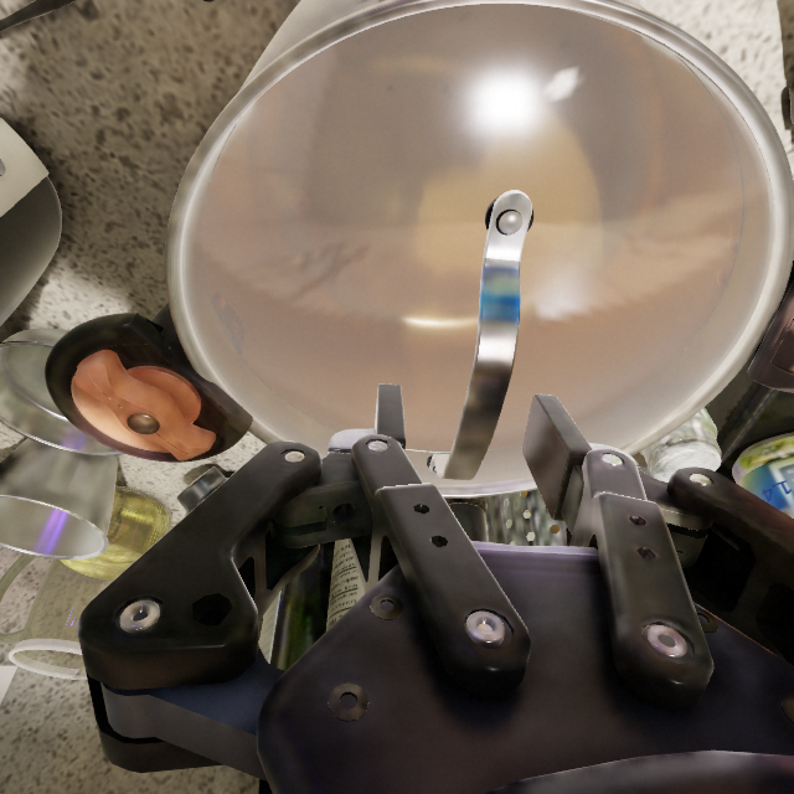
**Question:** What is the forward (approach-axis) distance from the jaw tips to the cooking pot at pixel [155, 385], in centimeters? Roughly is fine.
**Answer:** Approximately 6 centimeters.

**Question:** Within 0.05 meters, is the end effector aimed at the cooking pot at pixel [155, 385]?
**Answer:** no

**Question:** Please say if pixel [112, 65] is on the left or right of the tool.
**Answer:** I'm going with left.

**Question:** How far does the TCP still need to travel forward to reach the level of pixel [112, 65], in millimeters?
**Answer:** About 164 millimeters.

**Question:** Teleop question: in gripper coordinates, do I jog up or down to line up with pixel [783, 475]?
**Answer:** In the gripper's frame, pointing straight at pixel [783, 475] requires the gripper to move down.

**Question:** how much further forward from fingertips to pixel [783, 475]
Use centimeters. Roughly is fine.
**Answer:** 15 centimeters.

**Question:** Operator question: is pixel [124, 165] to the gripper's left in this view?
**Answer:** yes

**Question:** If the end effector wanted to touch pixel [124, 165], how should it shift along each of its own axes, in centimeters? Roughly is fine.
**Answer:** Shift 17 centimeters left, 7 centimeters up and 18 centimeters forward.

